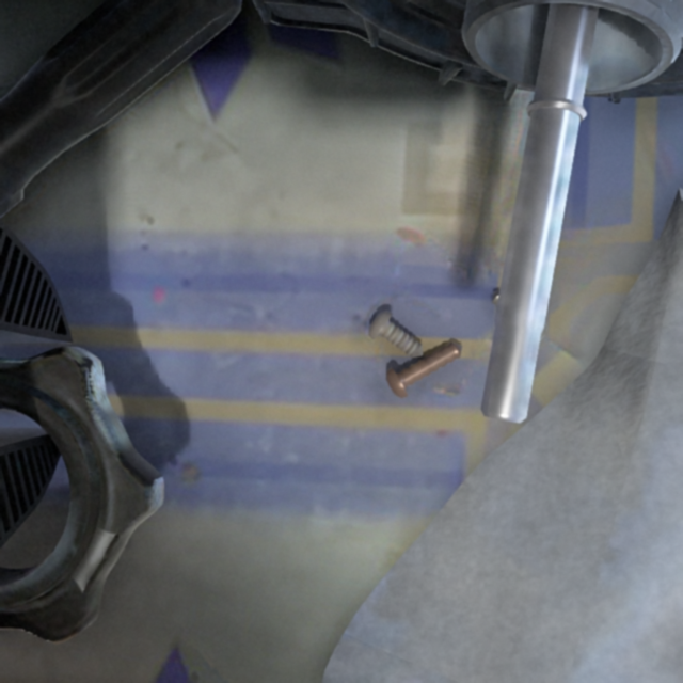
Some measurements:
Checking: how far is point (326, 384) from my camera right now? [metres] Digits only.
0.201
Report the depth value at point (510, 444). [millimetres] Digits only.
192
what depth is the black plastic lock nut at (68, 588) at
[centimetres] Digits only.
16.8
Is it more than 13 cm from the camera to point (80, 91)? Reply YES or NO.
YES
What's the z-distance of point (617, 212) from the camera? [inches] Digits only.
7.6
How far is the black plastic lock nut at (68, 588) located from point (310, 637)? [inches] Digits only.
2.5
